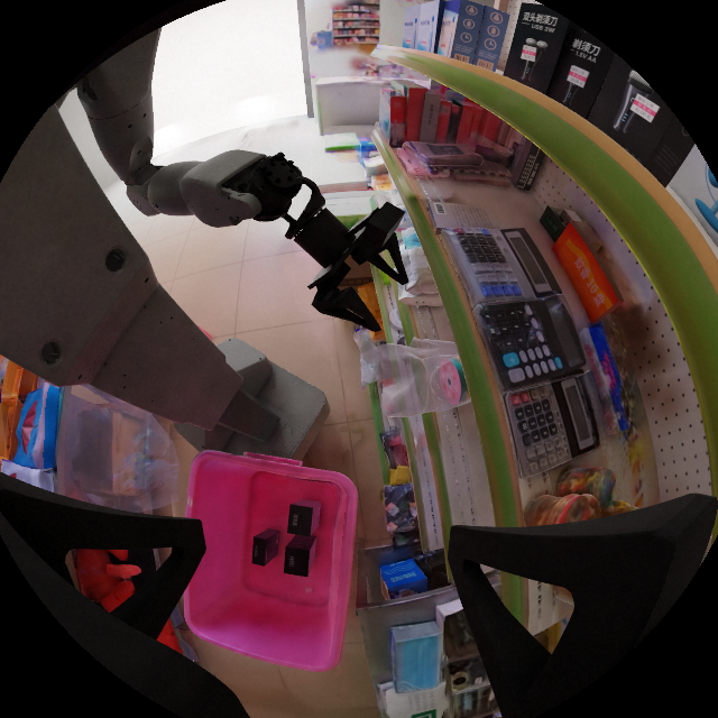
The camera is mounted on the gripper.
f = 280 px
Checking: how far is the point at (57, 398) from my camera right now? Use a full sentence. The point at (57, 398) lies at roughly 56.2 cm from the camera.
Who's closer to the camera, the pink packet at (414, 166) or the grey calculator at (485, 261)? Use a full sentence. Of the pink packet at (414, 166) and the grey calculator at (485, 261), the camera is closer to the grey calculator.
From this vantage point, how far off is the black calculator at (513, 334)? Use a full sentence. In this image, the depth of the black calculator at (513, 334) is roughly 32.8 cm.
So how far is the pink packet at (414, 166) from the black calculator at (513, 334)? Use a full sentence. Going straight from the pink packet at (414, 166) to the black calculator at (513, 334) covers 45.8 cm.
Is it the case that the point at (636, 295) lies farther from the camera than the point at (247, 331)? No.
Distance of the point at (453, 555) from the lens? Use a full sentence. Seen from the camera, the point at (453, 555) lies at a depth of 7.0 cm.
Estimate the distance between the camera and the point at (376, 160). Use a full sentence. From the lens, the point at (376, 160) is about 141.9 cm away.
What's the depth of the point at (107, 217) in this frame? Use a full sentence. In this image, the depth of the point at (107, 217) is roughly 15.8 cm.
